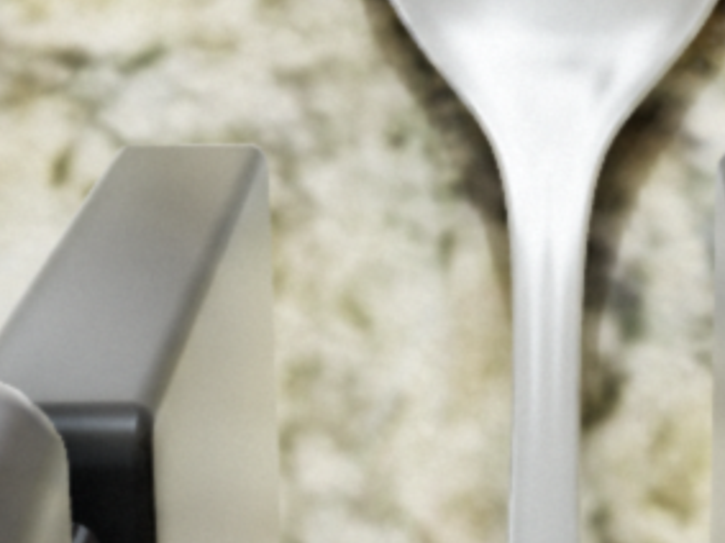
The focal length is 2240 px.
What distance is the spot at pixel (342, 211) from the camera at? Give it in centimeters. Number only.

17.8

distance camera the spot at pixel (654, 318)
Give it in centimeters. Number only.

17.3

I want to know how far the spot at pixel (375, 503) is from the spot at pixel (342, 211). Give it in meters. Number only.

0.023

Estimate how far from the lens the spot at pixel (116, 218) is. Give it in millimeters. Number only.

95

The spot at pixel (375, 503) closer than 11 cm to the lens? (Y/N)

N

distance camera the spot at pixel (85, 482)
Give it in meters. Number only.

0.074

